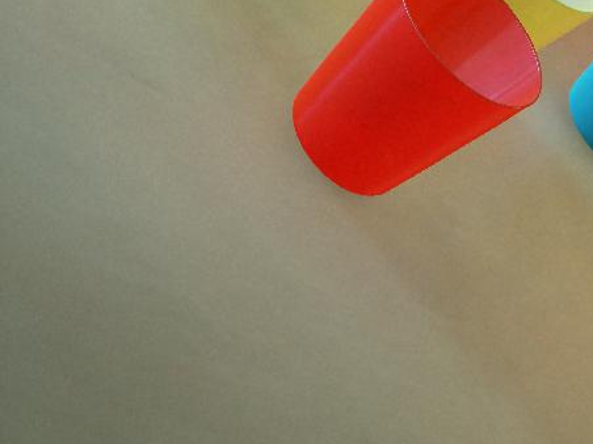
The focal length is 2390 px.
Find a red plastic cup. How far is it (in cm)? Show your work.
Pixel: (377, 104)
Edges: (347, 30), (476, 138)
Size in pixels = √((476 - 347)² + (138 - 30)²) = 168 px
Physical size ≈ 6.8 cm
Depth = focal length × physical size / size in pixels = 2390 × 6.8 / 168 = 96.7 cm
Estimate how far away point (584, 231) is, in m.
1.115
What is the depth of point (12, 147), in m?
0.860
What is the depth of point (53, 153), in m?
0.874
